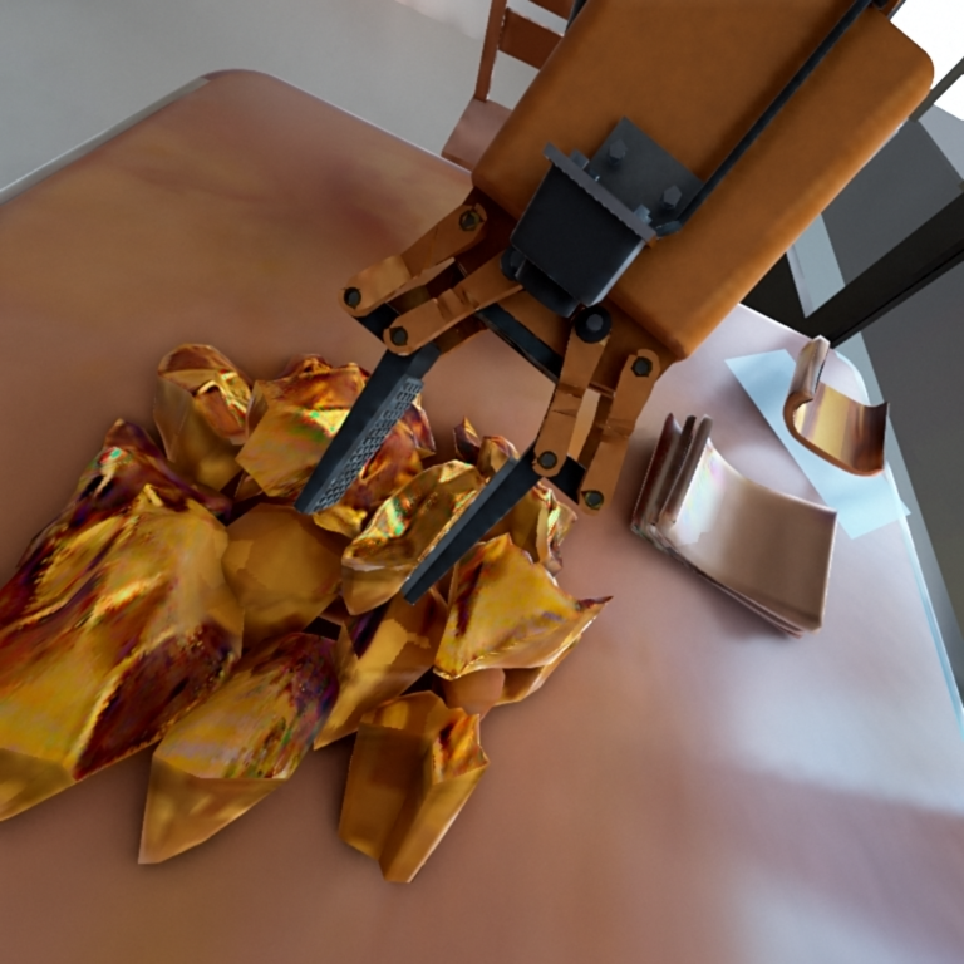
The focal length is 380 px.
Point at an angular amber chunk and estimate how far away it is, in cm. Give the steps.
Pixel: (398, 783)
Endpoints: (356, 848), (446, 706)
Apparent span = √((446 − 356)² + (848 − 706)²) = 168 px
Real span ≈ 7.3 cm
Depth = focal length × real span ÷ apparent span = 380 × 7.3 ÷ 168 = 16.5 cm
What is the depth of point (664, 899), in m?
0.200
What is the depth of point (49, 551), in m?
0.165
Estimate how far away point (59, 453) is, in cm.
21.4
